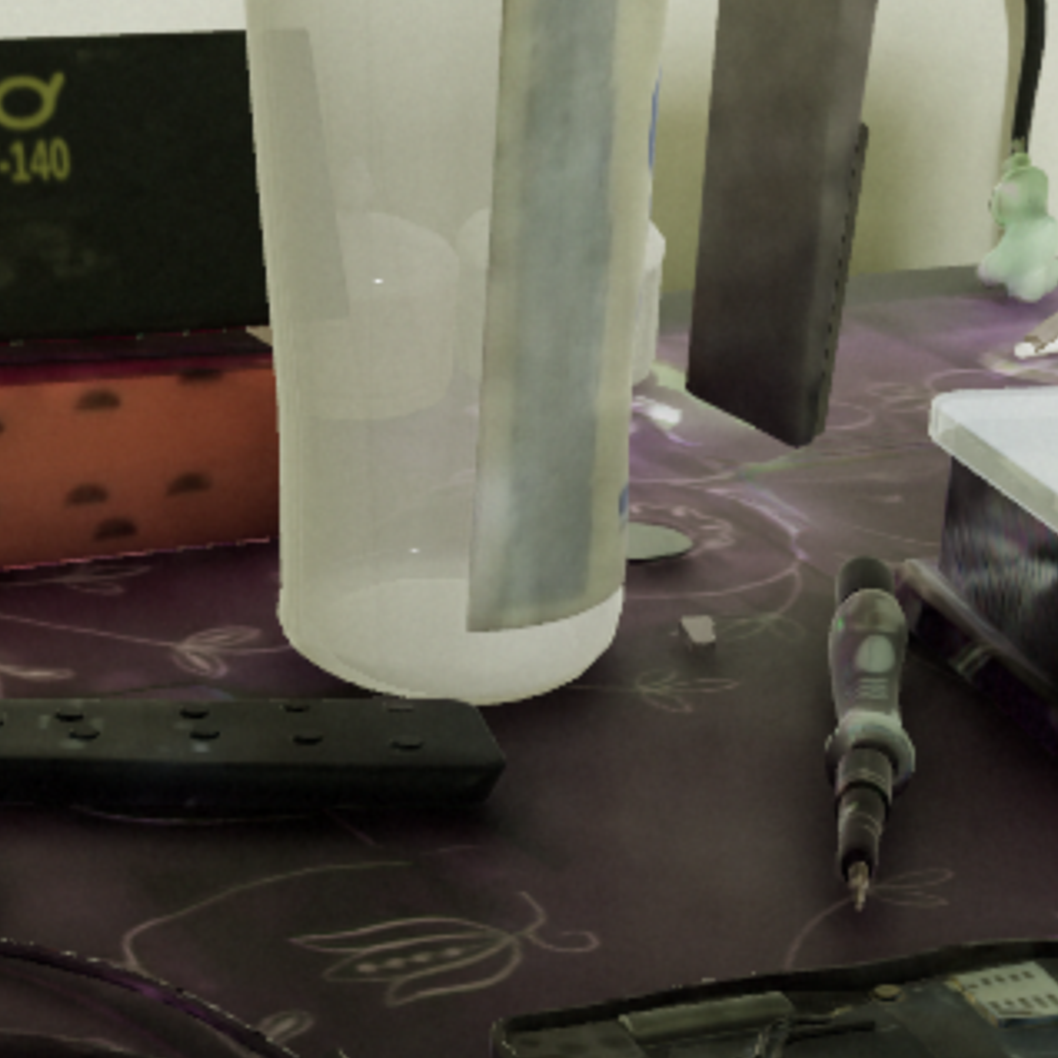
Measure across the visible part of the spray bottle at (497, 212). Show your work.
Real span ≈ 7.7 cm
Edge pixels: (260, 194), (648, 225)
Span in the image = sqrt((648 - 260)^2 + (225 - 194)^2) = 389 px
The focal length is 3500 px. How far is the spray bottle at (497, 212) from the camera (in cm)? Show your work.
Depth = focal length * real span / span in the image = 3500 * 7.7 / 389 = 69.3 cm
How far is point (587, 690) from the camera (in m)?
0.727
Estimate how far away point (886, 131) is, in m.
1.044
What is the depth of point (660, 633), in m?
0.757
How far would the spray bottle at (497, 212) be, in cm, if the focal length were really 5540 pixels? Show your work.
Depth = focal length * real span / span in the image = 5540 * 7.7 / 389 = 109.7 cm
